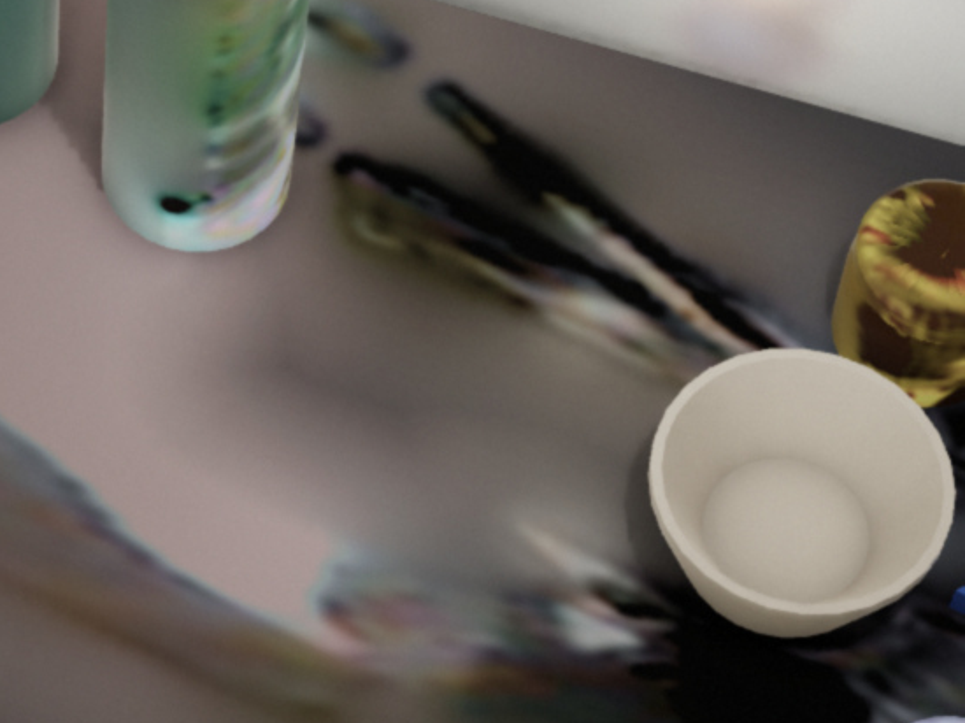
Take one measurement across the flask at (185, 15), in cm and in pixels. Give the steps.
Physical size ~ 7.1 cm
Edge pixels: (107, 12), (306, 20)
Size in pixels = sqrt((306 - 107)**2 + (20 - 12)**2) = 199 px
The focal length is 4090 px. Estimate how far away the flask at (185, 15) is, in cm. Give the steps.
Distance = focal length * physical size / size in pixels = 4090 * 7.1 / 199 = 145.9 cm
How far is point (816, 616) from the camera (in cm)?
141.3
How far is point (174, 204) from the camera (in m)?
1.51
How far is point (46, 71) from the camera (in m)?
1.56
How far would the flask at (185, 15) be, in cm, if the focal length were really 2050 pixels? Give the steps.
Distance = focal length * physical size / size in pixels = 2050 * 7.1 / 199 = 73.1 cm
